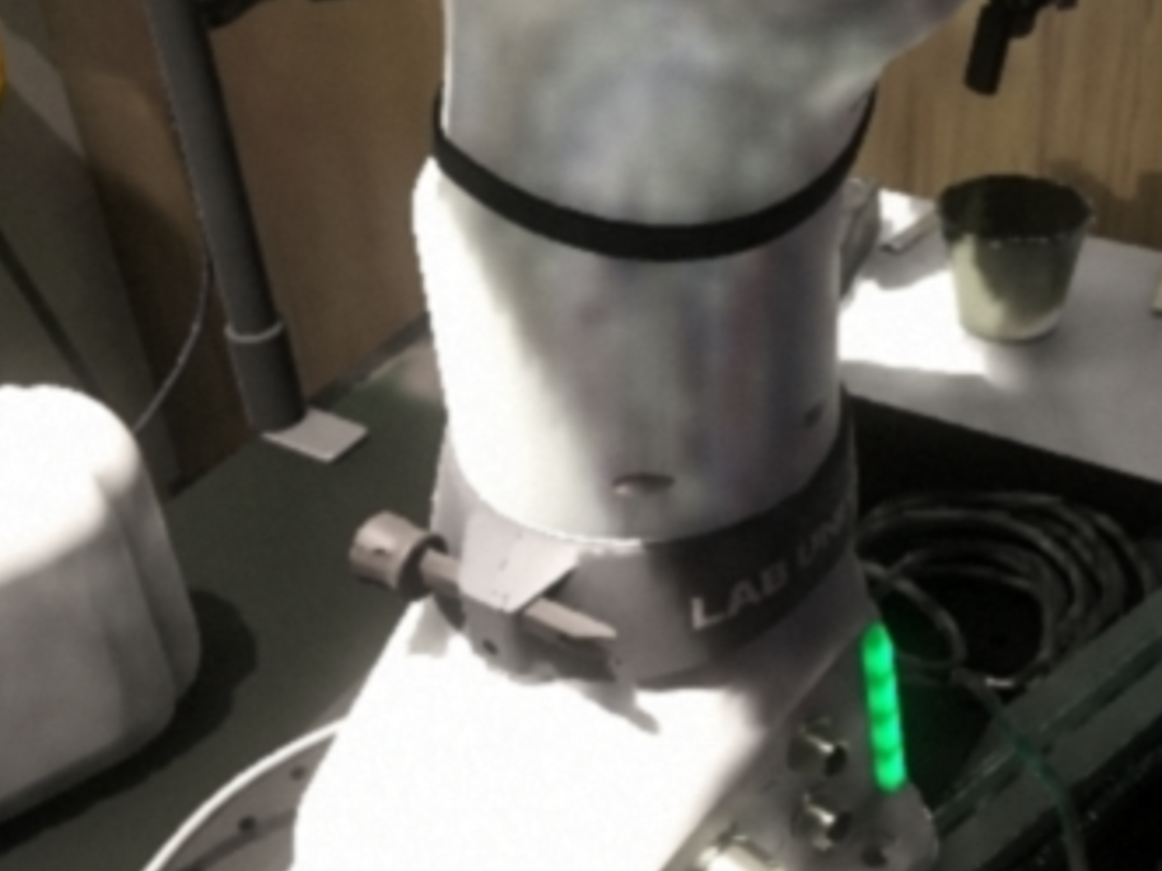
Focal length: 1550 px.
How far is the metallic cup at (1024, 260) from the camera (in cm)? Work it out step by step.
Physical size ≈ 5.7 cm
Endpoints: (949, 260), (1077, 260)
Size in pixels = 1077 - 949 = 128 px
Depth = focal length × physical size / size in pixels = 1550 × 5.7 / 128 = 69.0 cm
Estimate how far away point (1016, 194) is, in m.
0.74
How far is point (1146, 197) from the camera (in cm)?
102.2
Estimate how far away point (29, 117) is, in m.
1.64
